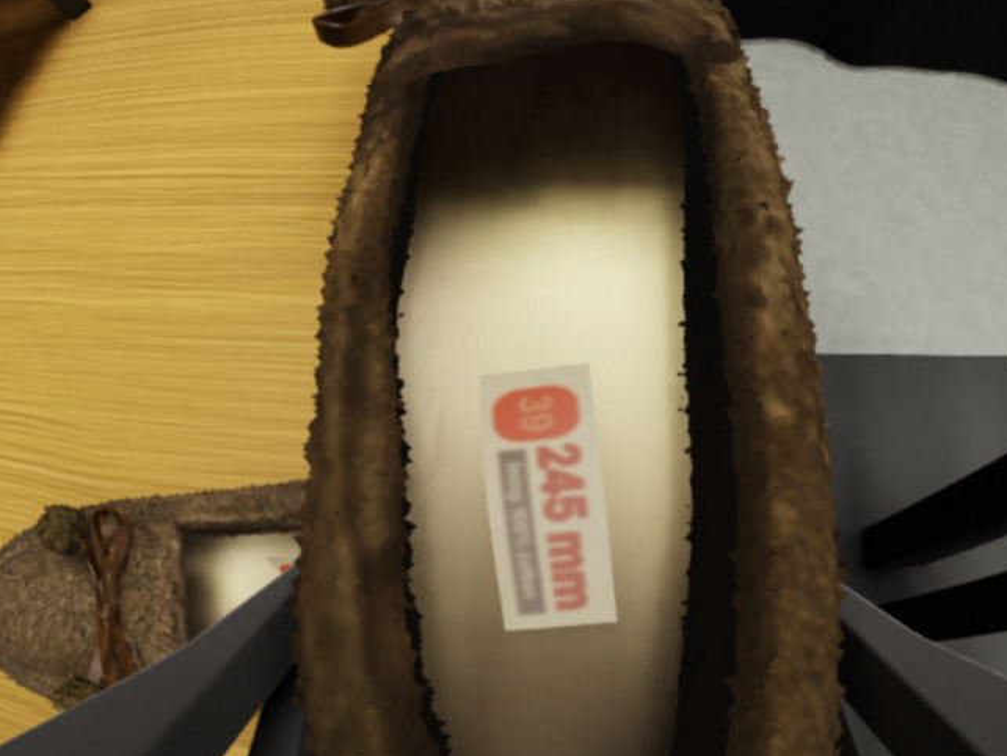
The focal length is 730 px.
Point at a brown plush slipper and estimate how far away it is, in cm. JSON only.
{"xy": [552, 397], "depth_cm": 12.2}
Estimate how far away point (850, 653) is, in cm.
7.4
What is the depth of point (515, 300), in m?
0.135
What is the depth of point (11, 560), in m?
0.227
